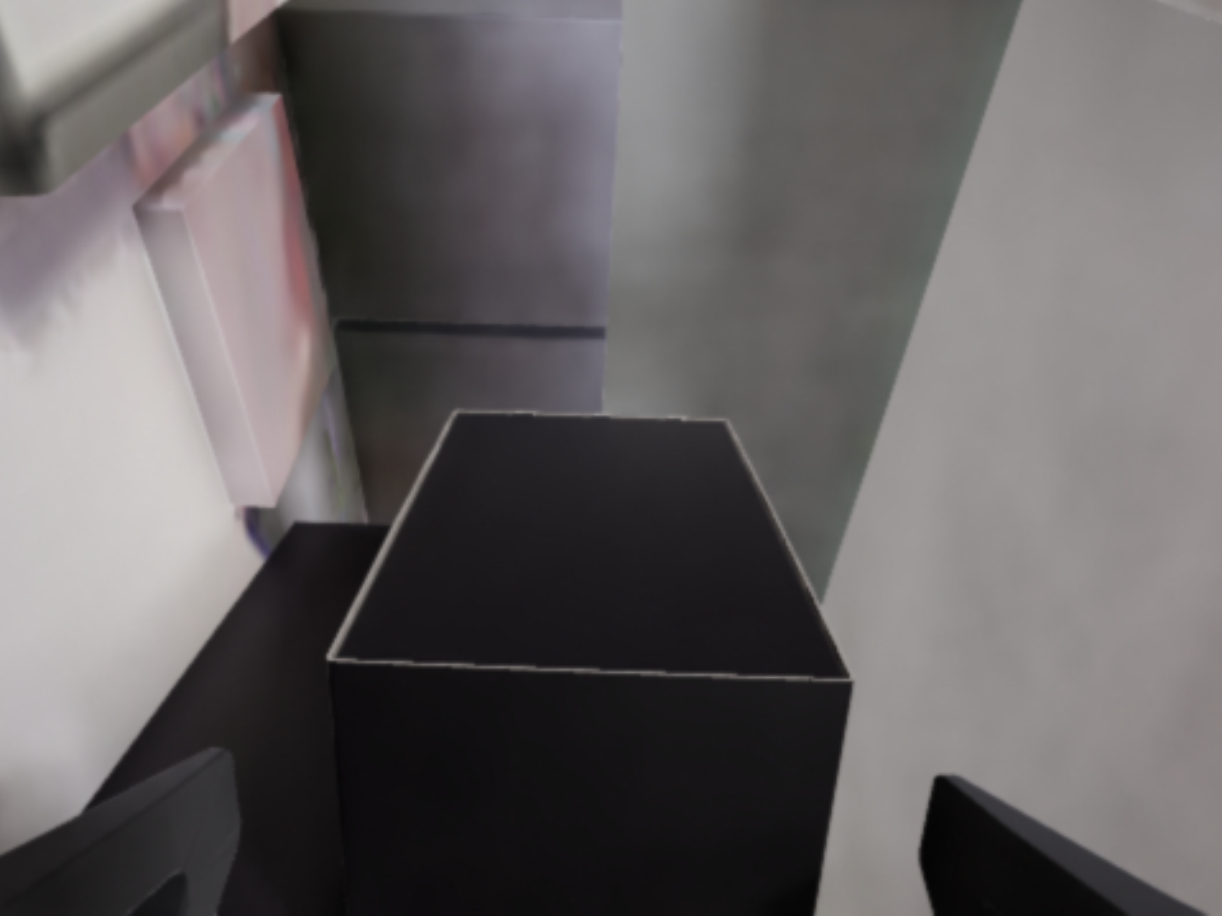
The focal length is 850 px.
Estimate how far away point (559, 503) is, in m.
0.141
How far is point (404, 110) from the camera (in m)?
0.235
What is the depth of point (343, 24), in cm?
22.1
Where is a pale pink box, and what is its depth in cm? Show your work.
Pixel: (241, 340)
Endpoints: (203, 132), (278, 494)
Apparent size = √((278 - 203)² + (494 - 132)²) = 370 px
Real size ≈ 8.1 cm
Depth = focal length · real size / apparent size = 850 · 8.1 / 370 = 18.6 cm
